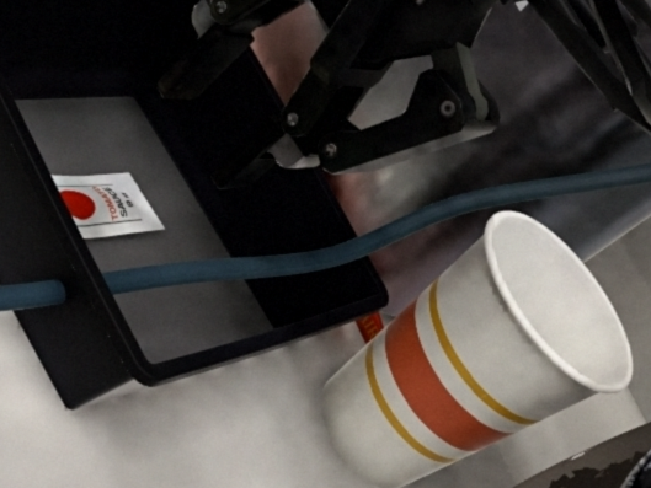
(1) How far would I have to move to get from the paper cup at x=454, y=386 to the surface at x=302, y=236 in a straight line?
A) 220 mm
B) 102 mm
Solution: B
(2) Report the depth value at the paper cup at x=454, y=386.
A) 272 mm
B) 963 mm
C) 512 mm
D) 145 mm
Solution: C
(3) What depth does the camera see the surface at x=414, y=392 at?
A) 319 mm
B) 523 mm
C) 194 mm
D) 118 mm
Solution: B
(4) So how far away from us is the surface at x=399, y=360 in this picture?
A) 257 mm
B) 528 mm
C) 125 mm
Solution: B
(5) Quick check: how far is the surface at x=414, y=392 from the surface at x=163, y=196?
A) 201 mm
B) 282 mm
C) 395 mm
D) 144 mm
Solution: D
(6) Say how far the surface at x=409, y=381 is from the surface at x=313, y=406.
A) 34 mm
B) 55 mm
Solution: B
